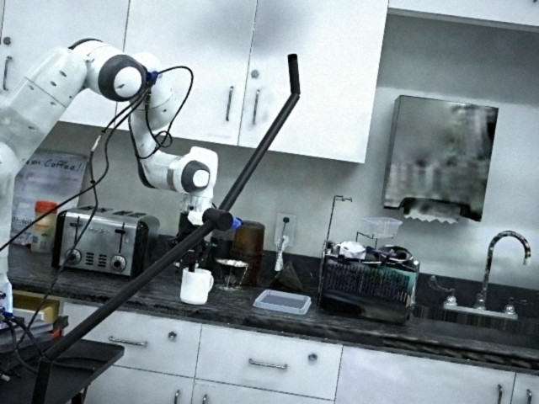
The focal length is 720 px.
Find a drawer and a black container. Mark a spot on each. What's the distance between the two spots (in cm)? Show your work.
Drawer: at (290, 365), depth ~ 201.2 cm
Black container: at (347, 276), depth ~ 209.4 cm
Difference across the image ~ 29.4 cm
Depth difference = 209.4 - 201.2 = 8.2 cm
Total distance = sqrt(difference across the image**2 + depth difference**2) = sqrt(29.4**2 + 8.2**2) = 30.5 cm
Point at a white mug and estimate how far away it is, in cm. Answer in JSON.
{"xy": [197, 284], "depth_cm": 200.3}
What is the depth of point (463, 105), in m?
2.331
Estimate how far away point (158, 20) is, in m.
2.259
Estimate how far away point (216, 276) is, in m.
2.451
